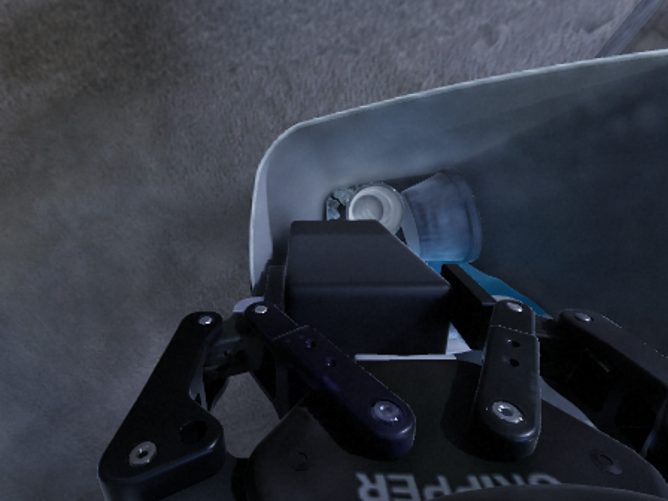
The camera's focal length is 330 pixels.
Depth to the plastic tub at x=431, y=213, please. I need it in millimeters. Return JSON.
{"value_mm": 403}
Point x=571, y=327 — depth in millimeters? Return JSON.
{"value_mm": 118}
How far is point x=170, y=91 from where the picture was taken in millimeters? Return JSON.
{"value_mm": 453}
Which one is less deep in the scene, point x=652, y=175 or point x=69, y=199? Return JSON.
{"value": "point x=652, y=175"}
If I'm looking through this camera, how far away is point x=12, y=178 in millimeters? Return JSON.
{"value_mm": 458}
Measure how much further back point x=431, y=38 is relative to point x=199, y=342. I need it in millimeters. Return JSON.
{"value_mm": 370}
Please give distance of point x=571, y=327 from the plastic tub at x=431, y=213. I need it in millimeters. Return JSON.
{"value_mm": 294}
